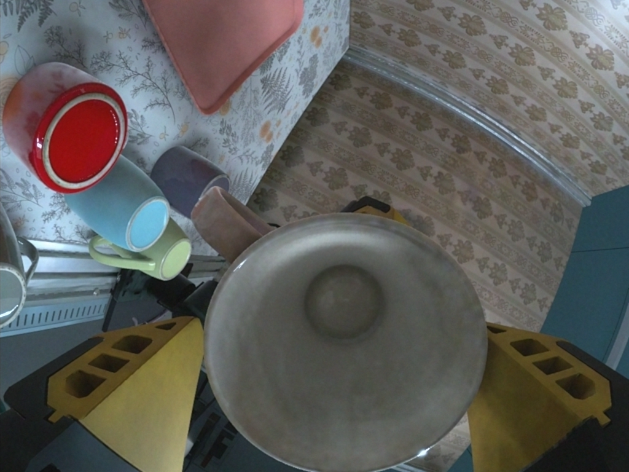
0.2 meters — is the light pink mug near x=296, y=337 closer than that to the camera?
Yes.
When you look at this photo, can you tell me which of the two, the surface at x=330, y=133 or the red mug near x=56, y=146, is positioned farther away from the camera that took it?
surface at x=330, y=133
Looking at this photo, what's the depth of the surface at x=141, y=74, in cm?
23.5
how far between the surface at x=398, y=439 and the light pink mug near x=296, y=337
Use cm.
8.1
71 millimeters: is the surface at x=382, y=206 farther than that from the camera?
Yes.
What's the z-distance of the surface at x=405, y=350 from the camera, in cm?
12.4
